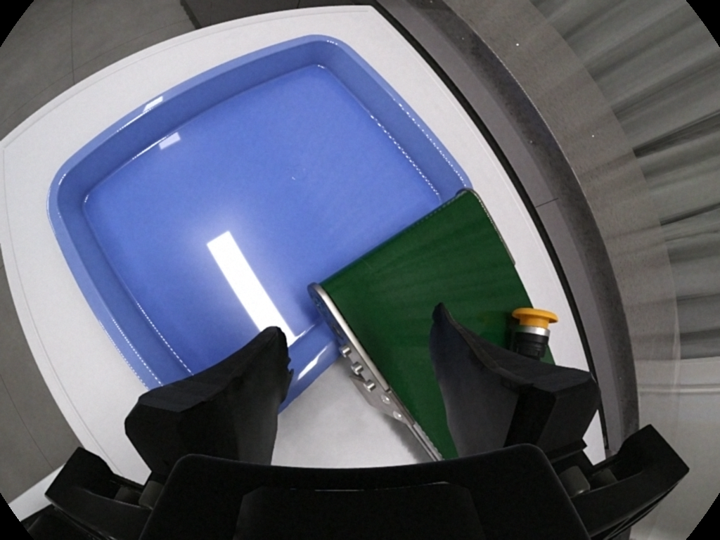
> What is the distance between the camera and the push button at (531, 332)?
17.9 centimeters
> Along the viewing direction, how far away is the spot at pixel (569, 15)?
42.5 centimeters
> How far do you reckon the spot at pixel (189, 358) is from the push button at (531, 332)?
24.5 centimeters
